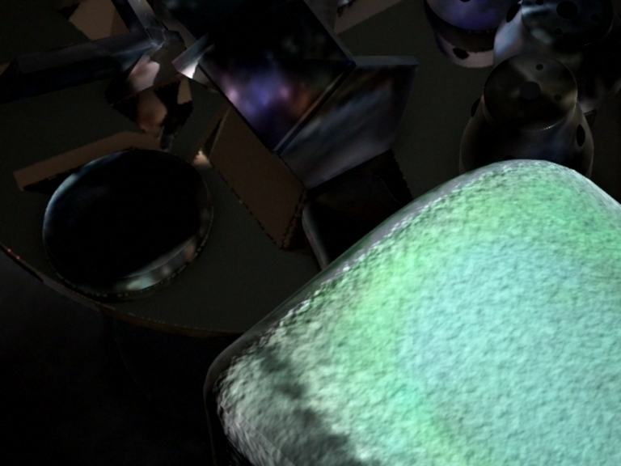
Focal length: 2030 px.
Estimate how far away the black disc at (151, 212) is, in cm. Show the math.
True size ≈ 10.3 cm
Edge pixels: (44, 248), (210, 193)
Size in the image = √((210 − 44)² + (248 − 193)²) = 175 px
Distance from the camera = focal length × true size ÷ size in the image = 2030 × 10.3 ÷ 175 = 119.5 cm
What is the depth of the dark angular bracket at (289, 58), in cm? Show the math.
True size ≈ 12.8 cm
Edge pixels: (235, 9), (389, 148)
Size in the image = √((389 − 235)² + (148 − 9)²) = 207 px
Distance from the camera = focal length × true size ÷ size in the image = 2030 × 12.8 ÷ 207 = 125.5 cm
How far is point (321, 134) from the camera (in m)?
1.18
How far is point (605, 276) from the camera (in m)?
0.69
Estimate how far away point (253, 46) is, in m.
1.18
